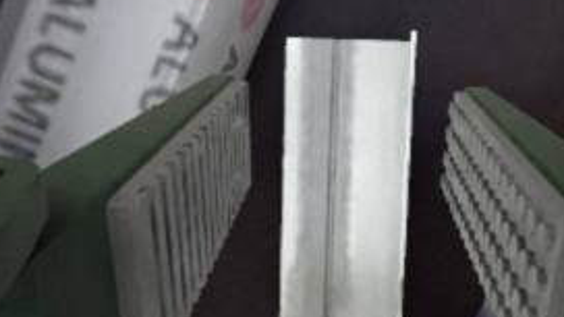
Is the point at (7, 98) on the gripper's right or left side?
A. left B. right
Answer: A. left
Operator here: in the gripper camera, should I jog up or down to aim at the profile offcut?
A. down B. up
Answer: A. down
In the direction the gripper is pointing, how far off is the profile offcut?
Answer: 0.3 inches
